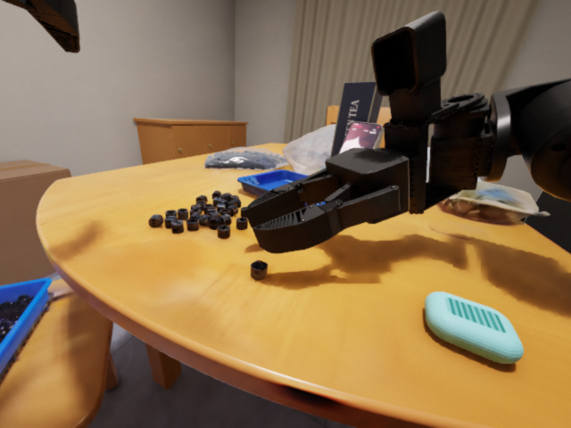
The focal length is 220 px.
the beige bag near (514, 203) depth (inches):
17.5
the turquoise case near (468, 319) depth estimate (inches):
6.9
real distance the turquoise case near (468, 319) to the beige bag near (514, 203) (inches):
15.5
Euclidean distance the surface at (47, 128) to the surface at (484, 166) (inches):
82.3
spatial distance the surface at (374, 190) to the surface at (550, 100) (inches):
7.6
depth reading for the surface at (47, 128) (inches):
49.7
